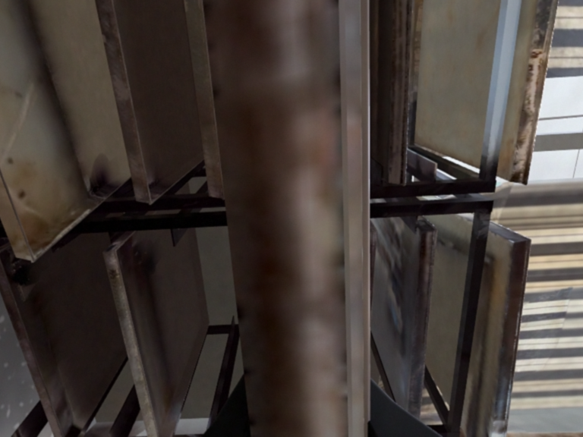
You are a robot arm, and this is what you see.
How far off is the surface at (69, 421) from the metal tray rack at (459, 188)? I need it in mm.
916

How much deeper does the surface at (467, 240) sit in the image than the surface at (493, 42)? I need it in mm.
115

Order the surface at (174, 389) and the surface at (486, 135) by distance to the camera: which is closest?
surface at (486, 135)

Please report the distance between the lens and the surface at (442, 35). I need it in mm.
741

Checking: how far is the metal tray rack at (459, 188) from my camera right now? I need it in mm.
577

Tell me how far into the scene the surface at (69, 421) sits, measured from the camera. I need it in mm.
775

